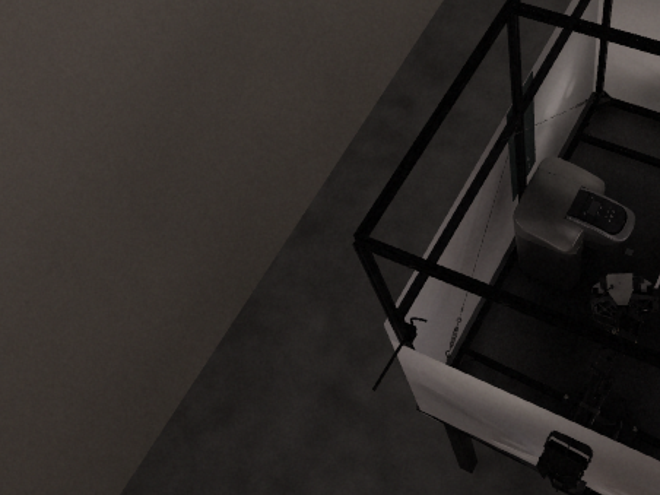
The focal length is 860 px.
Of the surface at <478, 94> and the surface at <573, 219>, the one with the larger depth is the surface at <478, 94>.
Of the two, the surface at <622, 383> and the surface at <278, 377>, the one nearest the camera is the surface at <622, 383>.
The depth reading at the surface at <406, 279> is 3.49 meters.
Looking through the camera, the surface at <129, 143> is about 2.59 meters away.
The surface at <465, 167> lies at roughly 3.68 meters from the camera.
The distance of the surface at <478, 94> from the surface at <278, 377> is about 1.53 meters.
